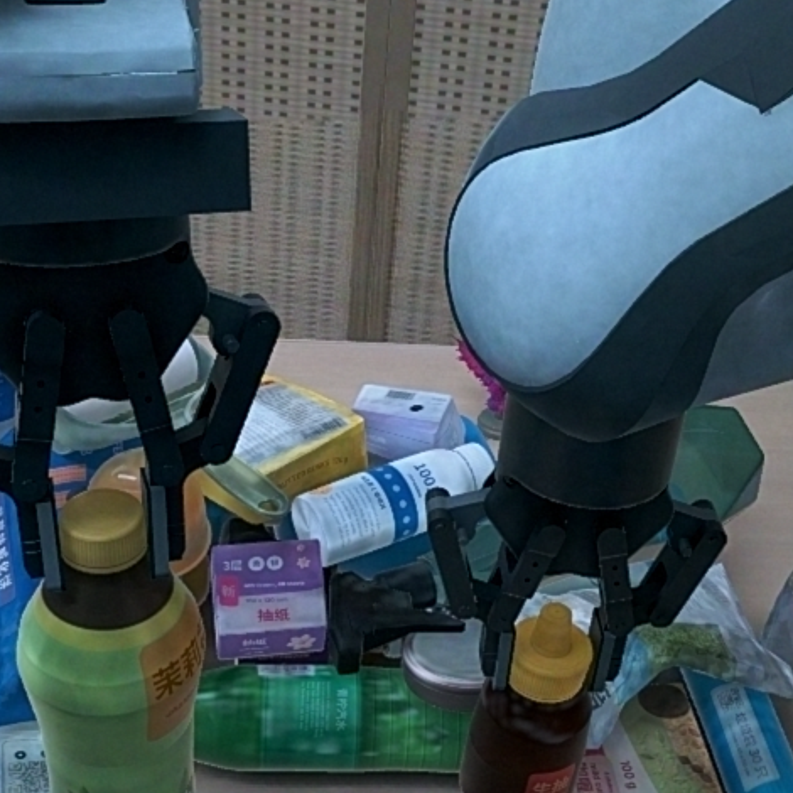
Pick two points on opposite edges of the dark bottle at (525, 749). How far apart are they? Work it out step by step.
Actual span ≈ 5.8 cm
Endpoints: (467, 737), (581, 761)
Span in the image = √((581 − 467)² + (761 − 737)²) = 116 px
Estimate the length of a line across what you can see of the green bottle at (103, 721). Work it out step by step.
Actual span ≈ 6.2 cm
Endpoints: (37, 721), (194, 721)
Span in the image = 194 − 37 = 157 px
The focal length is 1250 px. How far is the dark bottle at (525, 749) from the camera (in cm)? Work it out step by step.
Distance = focal length × actual span / span in the image = 1250 × 5.8 / 116 = 62.5 cm
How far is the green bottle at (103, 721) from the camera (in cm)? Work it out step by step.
Distance = focal length × actual span / span in the image = 1250 × 6.2 / 157 = 49.4 cm
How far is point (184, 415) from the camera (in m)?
0.786
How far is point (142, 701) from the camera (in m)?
0.464
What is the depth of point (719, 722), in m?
0.734
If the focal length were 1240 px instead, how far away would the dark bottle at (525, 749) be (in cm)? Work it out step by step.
Distance = focal length × actual span / span in the image = 1240 × 5.8 / 116 = 62.0 cm
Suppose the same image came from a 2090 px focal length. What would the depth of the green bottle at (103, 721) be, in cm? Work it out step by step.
Distance = focal length × actual span / span in the image = 2090 × 6.2 / 157 = 82.5 cm
